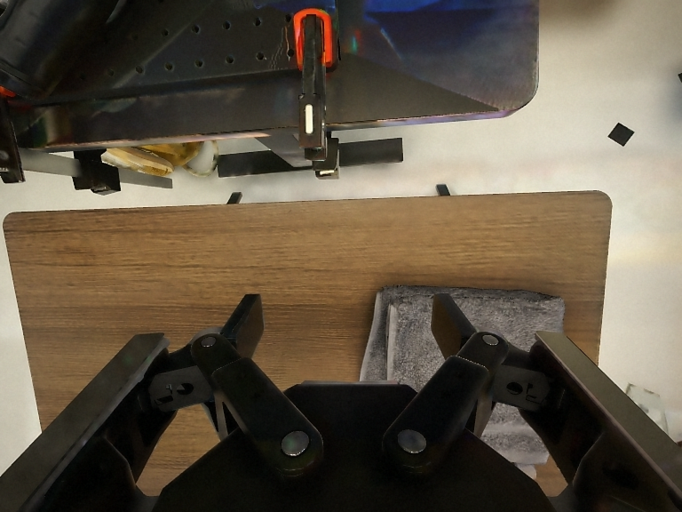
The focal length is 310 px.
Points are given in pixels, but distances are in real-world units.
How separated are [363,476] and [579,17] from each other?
4.307 ft

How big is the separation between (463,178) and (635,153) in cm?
51.7

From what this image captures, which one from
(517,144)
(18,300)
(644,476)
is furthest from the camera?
(517,144)

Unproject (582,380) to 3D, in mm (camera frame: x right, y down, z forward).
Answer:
(66, 34, 84)

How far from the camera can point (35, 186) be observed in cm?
106.1

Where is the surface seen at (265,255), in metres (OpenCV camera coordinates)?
(-0.079, 0.000, 0.320)

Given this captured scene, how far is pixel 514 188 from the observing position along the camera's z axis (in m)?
0.971

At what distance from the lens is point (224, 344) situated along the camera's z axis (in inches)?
4.22

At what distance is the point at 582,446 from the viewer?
85mm

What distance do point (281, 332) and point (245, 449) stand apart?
0.264m

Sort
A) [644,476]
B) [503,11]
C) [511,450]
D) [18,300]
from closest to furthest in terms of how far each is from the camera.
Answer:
[644,476]
[503,11]
[511,450]
[18,300]

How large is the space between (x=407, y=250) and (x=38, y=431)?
1.675 m

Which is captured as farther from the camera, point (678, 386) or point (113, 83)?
point (678, 386)

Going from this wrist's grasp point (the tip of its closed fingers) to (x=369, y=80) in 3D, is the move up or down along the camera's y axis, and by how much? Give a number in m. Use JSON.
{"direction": "up", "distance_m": 0.168}

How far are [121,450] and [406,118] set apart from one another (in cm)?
26.5

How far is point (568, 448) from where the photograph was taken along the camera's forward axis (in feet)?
0.281

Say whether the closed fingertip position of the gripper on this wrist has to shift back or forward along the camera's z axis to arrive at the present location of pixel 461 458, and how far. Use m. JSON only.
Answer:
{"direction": "back", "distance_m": 0.097}

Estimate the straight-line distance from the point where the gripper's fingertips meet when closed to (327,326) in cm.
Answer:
16.9

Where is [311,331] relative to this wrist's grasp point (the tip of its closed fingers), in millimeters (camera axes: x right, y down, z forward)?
(-34, 57, 161)

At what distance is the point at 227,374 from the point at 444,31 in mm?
289

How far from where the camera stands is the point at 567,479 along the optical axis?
0.085m

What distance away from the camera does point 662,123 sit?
922mm

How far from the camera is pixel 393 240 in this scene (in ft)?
1.016

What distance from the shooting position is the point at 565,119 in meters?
0.936

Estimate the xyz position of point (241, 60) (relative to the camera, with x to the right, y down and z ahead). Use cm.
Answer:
(-7.9, -15.5, 24.5)

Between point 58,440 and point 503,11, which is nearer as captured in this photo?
point 58,440
